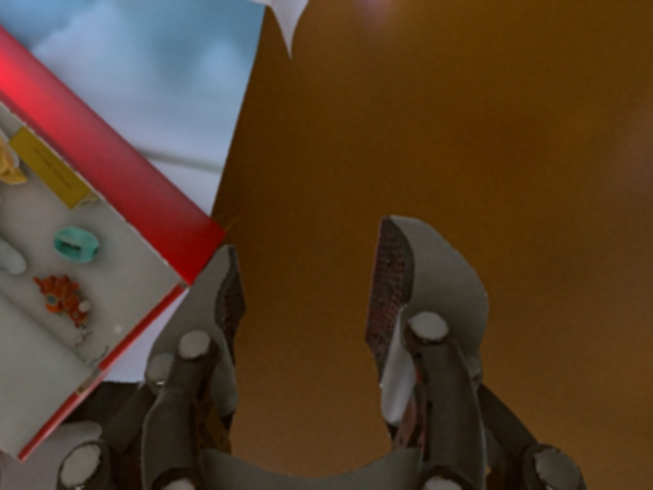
The segment joining the teal pencil sharpener seen at (71, 248) and the spot at (255, 181) has a length of 29.7 inches.
A string stretched from the spot at (323, 440) to the spot at (68, 387) would measure 45.0 inches.
From the viewpoint of this photo, the teal pencil sharpener seen at (71, 248) is 11.3 inches away.
From the viewpoint of this photo, the spot at (514, 180) is 41.7 inches away.
The actual distance between the spot at (533, 398) and the spot at (291, 256) is close to 36.8 inches.
